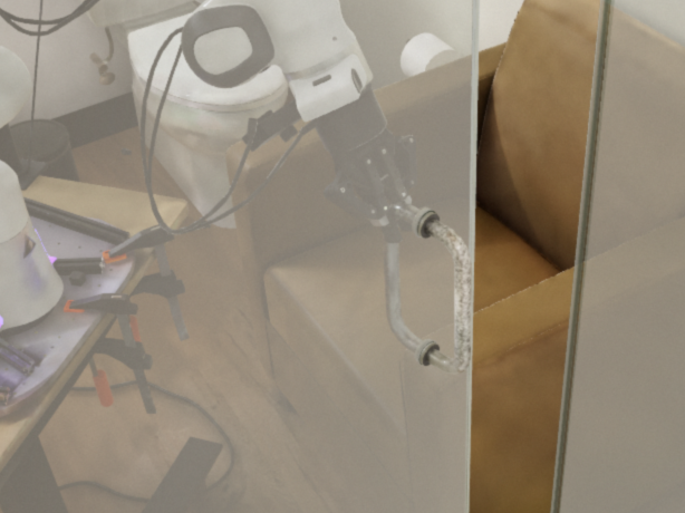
Prompt: How far into the scene is the spot at pixel 547,340, counting from the camera?
(A) 117 cm
(B) 78 cm
(C) 173 cm
Response: C

Prompt: what depth is the spot at pixel 557,10 at
(A) 100 cm
(B) 216 cm
Response: B

Prompt: I'd like the distance from the camera to the spot at pixel 517,123.
(A) 390 cm
(B) 683 cm
(C) 223 cm
(D) 128 cm
Response: C

Prompt: How much distance separates the camera from the spot at pixel 596,8?
(A) 660 cm
(B) 216 cm
(C) 313 cm
(D) 455 cm
Response: B

Prompt: What's the 3D distance the spot at pixel 517,123 to the spot at pixel 547,340?
(A) 64 cm
(B) 108 cm
Response: A

Prompt: Camera distance of the spot at pixel 529,339?
(A) 85 cm
(B) 172 cm
(C) 121 cm
(D) 60 cm
Response: B

Prompt: So how far is the spot at pixel 529,339 from the spot at pixel 557,10?
(A) 39 cm
(B) 10 cm
(C) 20 cm
(D) 76 cm
Response: D

Prompt: Could you check if the spot at pixel 515,354 is closer to the camera than 100 cm?
(A) Yes
(B) No
Response: B

